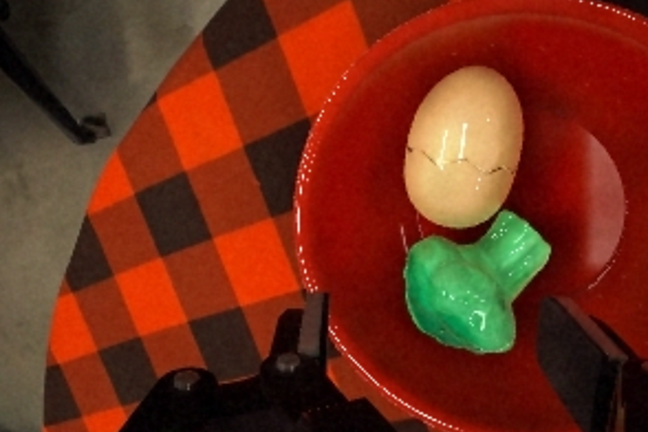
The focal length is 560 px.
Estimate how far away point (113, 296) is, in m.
0.352
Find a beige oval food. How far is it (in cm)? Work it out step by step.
Position in the image: (461, 128)
Opposite edges: (423, 102), (522, 128)
Size in pixels = sqrt((522 - 423)**2 + (128 - 102)**2) = 102 px
Physical size ~ 3.8 cm
Distance from the camera = focal length * physical size / size in pixels = 560 * 3.8 / 102 = 20.9 cm
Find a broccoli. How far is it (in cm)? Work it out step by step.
Position in the image: (472, 309)
Opposite edges: (412, 251), (517, 294)
Size in pixels = sqrt((517 - 412)**2 + (294 - 251)**2) = 113 px
Physical size ~ 4.5 cm
Distance from the camera = focal length * physical size / size in pixels = 560 * 4.5 / 113 = 22.3 cm
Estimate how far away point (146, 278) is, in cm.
33.8
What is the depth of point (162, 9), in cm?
115.2
